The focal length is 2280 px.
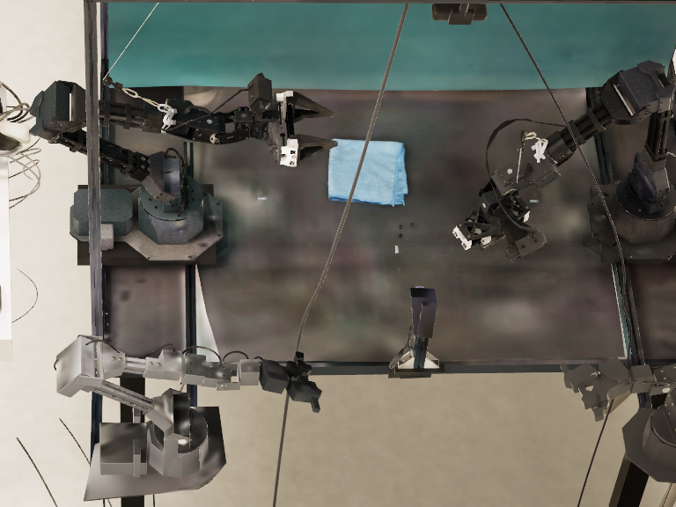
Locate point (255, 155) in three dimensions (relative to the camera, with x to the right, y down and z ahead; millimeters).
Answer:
(-169, -201, 4668)

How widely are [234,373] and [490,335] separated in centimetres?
50.5

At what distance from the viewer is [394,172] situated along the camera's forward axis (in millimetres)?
4654

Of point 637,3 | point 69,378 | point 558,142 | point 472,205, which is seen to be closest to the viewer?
point 637,3

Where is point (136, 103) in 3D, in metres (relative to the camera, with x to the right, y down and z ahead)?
(-0.419, -0.312, 4.736)

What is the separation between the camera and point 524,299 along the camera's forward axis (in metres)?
4.49

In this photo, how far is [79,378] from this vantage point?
12.763ft

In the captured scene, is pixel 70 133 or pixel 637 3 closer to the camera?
pixel 637 3

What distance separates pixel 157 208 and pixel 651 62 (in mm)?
987

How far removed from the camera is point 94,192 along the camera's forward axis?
389.6 cm

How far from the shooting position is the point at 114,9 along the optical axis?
4.61 metres

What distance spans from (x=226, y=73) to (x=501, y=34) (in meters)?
0.58

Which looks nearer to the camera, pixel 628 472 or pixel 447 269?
pixel 447 269

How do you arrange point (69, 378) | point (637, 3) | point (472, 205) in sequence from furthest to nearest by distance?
1. point (472, 205)
2. point (69, 378)
3. point (637, 3)

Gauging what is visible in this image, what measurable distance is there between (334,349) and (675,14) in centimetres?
103.4

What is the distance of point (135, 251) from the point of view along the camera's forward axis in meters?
4.44

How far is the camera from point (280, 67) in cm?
474.8

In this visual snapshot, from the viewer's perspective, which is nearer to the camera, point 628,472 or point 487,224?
point 487,224

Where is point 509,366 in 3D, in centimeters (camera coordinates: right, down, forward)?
(33.1, 21.8, 439.5)

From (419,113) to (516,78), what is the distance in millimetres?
220

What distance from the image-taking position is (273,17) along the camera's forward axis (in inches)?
183.37

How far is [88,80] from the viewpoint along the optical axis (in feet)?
12.02

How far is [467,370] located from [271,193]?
561 millimetres
